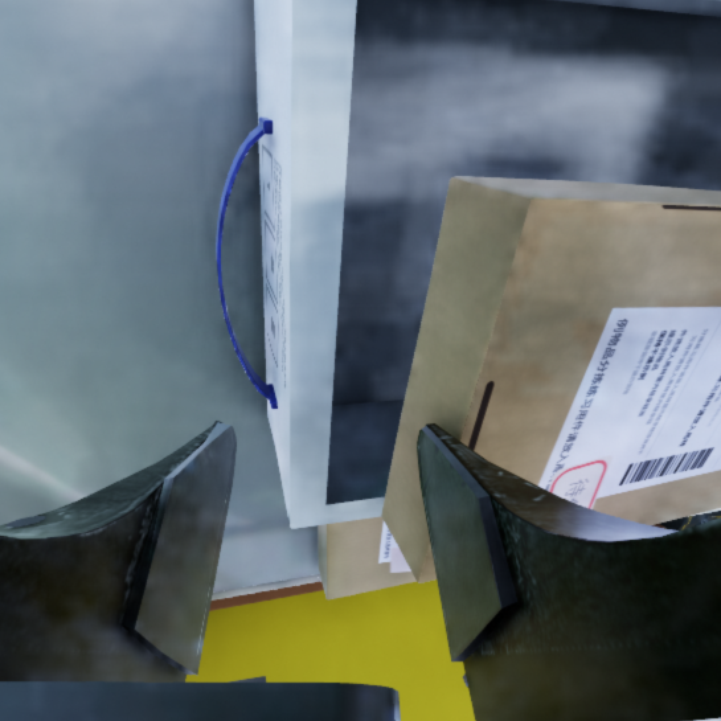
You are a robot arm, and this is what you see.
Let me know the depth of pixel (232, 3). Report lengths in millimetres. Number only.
185
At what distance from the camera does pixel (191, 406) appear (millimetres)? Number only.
263
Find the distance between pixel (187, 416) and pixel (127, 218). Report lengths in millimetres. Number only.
111
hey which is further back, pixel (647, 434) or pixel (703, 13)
pixel (703, 13)
